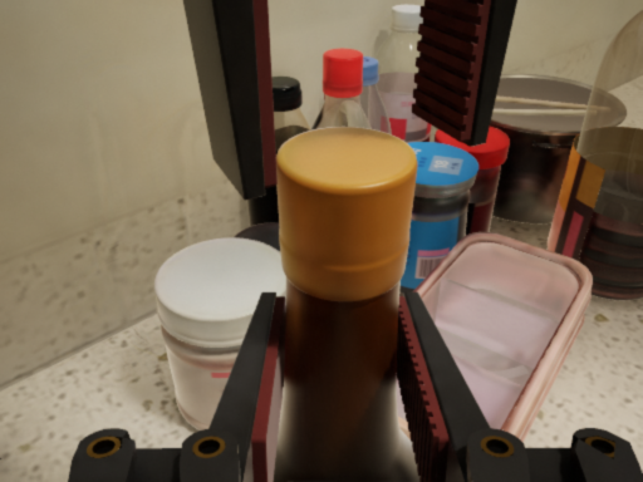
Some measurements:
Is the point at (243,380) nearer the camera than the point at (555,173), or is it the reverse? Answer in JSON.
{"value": "point at (243,380)"}
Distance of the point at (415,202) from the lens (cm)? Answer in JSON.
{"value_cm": 50.1}
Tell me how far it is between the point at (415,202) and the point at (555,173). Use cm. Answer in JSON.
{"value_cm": 20.3}
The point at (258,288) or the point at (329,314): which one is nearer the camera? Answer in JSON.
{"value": "point at (329,314)"}
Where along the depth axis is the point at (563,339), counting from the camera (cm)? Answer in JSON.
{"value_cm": 40.1}
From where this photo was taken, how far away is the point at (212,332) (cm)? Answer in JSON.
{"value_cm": 35.8}
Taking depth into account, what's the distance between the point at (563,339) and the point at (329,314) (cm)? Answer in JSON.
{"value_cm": 30.7}
